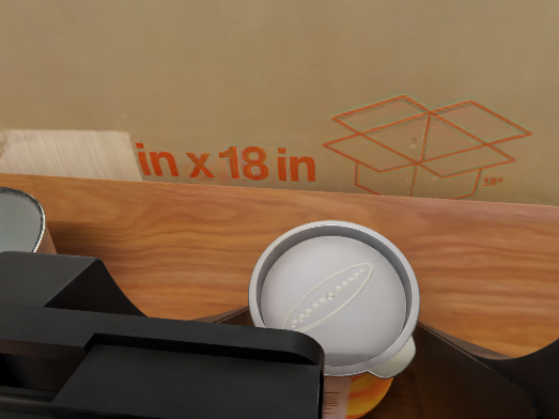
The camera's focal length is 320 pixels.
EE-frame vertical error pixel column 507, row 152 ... up 3 centimeters
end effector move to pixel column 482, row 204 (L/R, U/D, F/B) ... right 11 centimeters, up 1 centimeter and forward 10 centimeters
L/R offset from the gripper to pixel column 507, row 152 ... right 13 centimeters
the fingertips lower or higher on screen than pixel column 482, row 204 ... lower
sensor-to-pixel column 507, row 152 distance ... 26 centimeters
